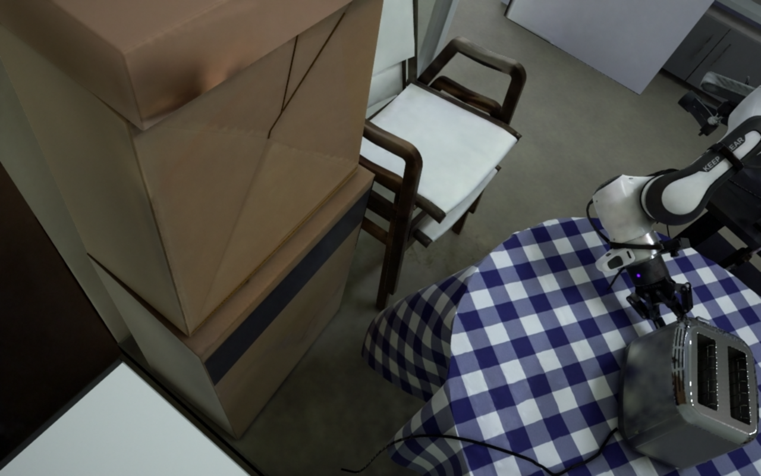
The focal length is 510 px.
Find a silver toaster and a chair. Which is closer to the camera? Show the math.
Silver toaster: pixel (673, 402), depth ≈ 87.3 cm
Chair: pixel (424, 130), depth ≈ 163.1 cm
Depths: 87.3 < 163.1
Answer: silver toaster
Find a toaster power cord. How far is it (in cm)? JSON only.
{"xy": [518, 455], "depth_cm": 89.1}
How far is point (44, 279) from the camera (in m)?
1.118
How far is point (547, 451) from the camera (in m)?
0.953
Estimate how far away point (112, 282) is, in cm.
99.7
